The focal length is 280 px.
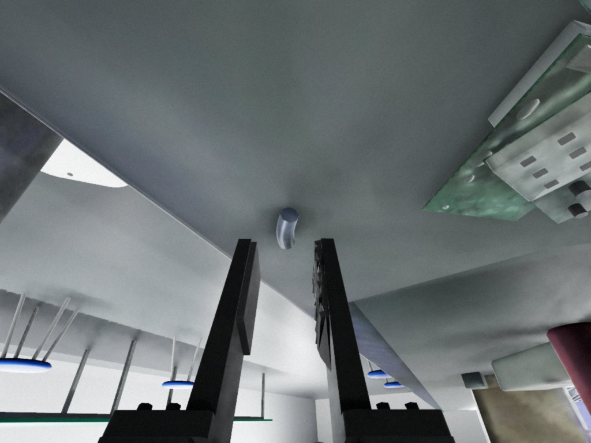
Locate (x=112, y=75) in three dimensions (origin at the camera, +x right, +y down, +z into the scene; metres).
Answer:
(-0.059, -0.047, 0.089)

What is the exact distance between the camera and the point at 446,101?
0.101 m

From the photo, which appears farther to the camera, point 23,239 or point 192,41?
point 23,239

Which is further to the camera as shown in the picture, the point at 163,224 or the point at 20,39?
the point at 163,224

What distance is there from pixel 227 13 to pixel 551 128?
0.356 ft

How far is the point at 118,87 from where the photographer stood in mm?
93

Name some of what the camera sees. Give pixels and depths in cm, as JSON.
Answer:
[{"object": "bent metal rod", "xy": [287, 216], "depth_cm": 14.1}]

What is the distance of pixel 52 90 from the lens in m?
0.093

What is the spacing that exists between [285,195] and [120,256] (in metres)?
1.790

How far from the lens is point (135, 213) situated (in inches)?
50.94

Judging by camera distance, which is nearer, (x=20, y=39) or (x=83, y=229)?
(x=20, y=39)

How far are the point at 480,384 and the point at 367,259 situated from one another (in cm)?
72.2

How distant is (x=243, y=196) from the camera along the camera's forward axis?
13.8 cm

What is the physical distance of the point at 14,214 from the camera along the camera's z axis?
1.269 meters

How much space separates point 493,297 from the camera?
272 millimetres

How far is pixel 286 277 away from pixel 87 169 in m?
0.705

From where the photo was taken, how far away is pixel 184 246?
154.2 centimetres

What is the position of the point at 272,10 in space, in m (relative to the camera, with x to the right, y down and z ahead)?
(-0.007, -0.059, 0.077)
